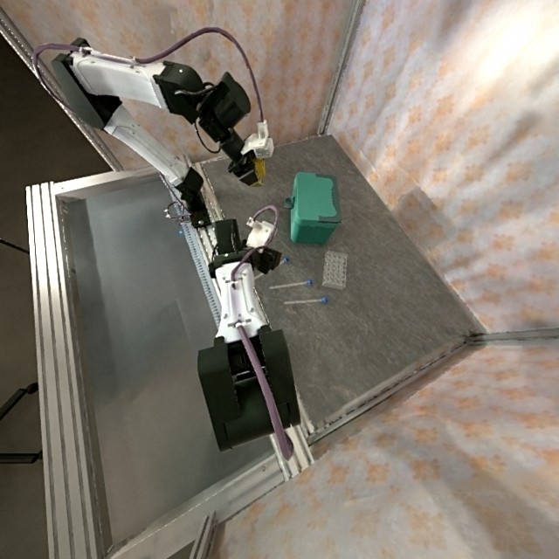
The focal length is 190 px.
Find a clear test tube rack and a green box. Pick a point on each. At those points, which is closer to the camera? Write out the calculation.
Clear test tube rack: pixel (334, 272), depth: about 71.9 cm
Green box: pixel (314, 210), depth: about 62.7 cm
Compare the depths: 62.7 < 71.9
Closer: green box
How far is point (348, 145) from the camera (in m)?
0.943
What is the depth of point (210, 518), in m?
0.447
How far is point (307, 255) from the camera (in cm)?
74.0
